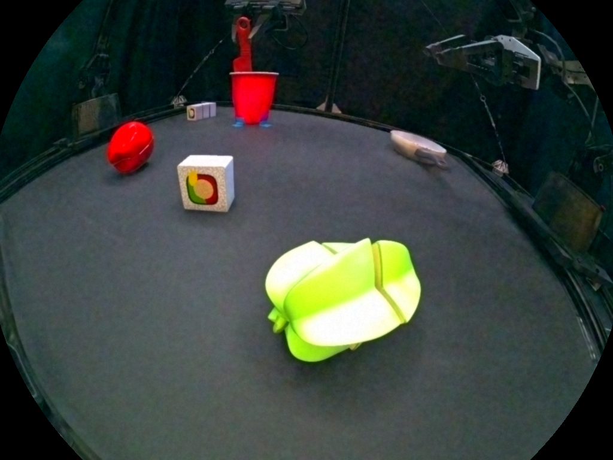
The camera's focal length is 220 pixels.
how far between the red toy apple at <139, 136> and the white frying pan at <437, 153>
Give it in millimetres.
=> 443 mm
Please estimate how far the red plastic cup at <252, 93> lies from the point at <259, 366>. Give it in millimetres.
=> 422 mm
Is the white frying pan at <437, 153> less than 130 mm out from the lens?
=> No
Find the real distance, not the image one, between the point at <265, 106> and the point at <324, 222>. Give it in millimetres.
=> 343 mm
How far away does the point at <265, 106> sit from the point where this was shot? Give it in millimetres.
=> 388 mm
So is the red plastic cup at <252, 93> further from the camera than 200 mm, would you say?
=> Yes
